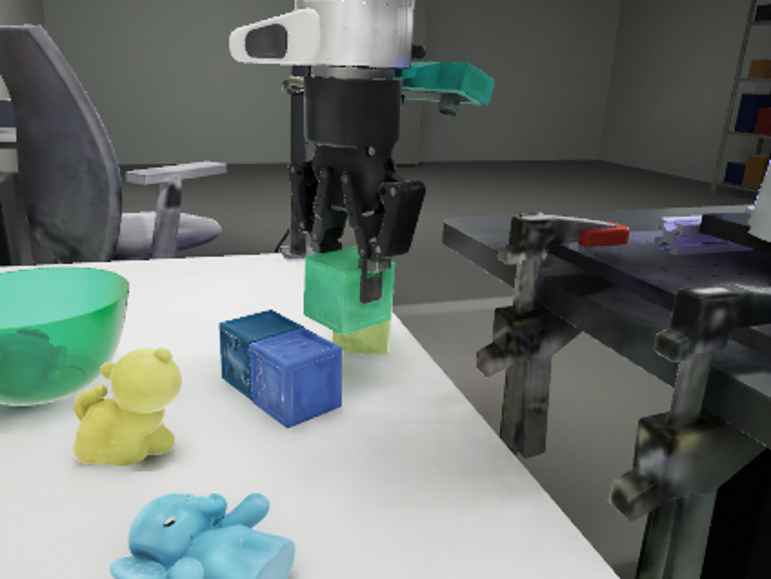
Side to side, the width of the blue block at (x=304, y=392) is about 7.4 cm.
